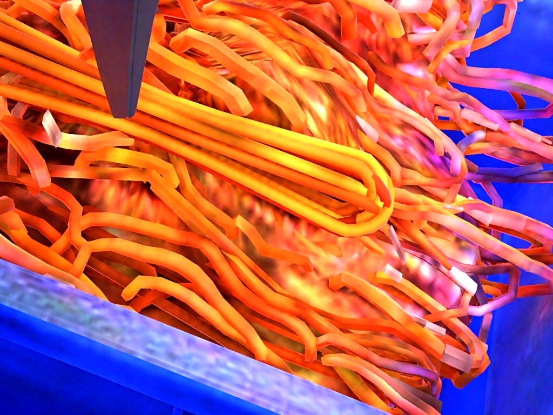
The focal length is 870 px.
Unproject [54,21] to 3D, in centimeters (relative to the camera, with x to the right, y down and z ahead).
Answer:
(-9.1, -7.7, 35.8)

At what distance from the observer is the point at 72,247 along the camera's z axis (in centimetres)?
34.6

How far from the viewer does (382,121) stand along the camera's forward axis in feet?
1.339

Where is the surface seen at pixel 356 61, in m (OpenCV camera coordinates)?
(0.034, -0.062, 0.368)

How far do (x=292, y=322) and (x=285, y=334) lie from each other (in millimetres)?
11

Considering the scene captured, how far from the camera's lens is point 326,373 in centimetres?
36.5

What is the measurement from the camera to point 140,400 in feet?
0.990

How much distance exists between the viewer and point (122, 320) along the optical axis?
271 millimetres

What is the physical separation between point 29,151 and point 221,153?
0.074 m

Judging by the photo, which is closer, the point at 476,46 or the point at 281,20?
the point at 281,20

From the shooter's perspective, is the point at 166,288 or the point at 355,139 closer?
the point at 166,288

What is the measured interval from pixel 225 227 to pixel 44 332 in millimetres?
104

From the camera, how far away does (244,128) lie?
33.4 cm

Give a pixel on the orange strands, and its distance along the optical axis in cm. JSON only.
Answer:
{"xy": [48, 255], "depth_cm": 32.7}

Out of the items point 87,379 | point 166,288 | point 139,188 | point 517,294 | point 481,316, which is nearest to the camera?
point 87,379

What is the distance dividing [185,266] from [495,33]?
229 mm

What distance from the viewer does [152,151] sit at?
13.73 inches

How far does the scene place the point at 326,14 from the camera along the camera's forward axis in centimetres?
38.4
